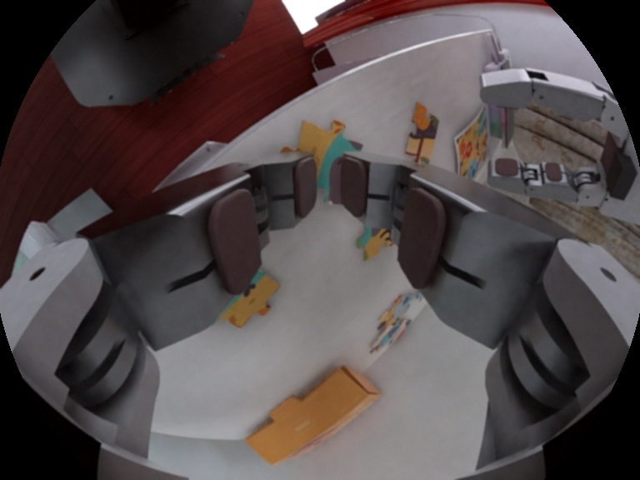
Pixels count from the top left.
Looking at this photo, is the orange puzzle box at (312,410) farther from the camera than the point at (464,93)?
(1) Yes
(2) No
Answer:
1
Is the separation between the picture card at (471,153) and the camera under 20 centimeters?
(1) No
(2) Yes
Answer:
1
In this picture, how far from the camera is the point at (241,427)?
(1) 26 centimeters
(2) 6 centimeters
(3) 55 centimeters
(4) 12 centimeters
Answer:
1
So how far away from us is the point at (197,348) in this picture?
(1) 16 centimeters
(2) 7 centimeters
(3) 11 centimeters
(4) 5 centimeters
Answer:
1
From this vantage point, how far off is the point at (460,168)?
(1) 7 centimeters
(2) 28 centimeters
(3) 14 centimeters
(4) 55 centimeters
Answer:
2
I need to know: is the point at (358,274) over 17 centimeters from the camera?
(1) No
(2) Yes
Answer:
2
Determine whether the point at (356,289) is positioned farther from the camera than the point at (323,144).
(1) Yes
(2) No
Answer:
1
